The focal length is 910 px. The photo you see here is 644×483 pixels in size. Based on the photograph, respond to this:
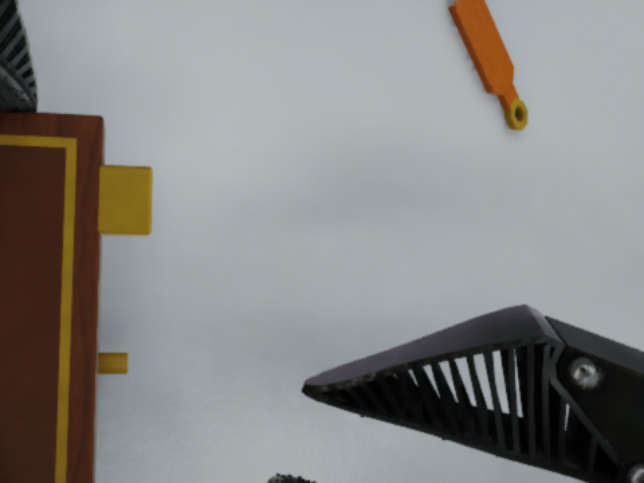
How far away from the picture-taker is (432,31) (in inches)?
14.78

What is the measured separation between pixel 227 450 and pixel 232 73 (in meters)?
0.121

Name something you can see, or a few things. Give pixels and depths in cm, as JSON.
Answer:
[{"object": "orange tag", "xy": [497, 78], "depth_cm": 39.9}]

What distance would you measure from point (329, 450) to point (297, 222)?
0.080 m

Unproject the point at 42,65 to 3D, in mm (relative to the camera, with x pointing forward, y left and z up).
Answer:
(249, 76, 48)

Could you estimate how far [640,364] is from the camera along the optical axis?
7.43 inches

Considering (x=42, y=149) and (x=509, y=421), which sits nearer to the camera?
(x=42, y=149)

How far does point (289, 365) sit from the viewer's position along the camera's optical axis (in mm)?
305

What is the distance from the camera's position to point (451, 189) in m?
0.377

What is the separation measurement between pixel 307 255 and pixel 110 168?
13.8 centimetres

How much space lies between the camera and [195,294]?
0.280 m

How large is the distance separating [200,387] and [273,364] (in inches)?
1.19

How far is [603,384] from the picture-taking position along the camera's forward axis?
0.181 m

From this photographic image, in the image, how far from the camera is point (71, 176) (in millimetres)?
182

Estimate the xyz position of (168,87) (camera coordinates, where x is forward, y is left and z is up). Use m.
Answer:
(0.278, 0.047, 0.047)

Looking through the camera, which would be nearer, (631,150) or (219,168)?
(219,168)

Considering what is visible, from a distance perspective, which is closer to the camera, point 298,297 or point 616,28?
point 298,297

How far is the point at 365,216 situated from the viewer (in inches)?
13.30
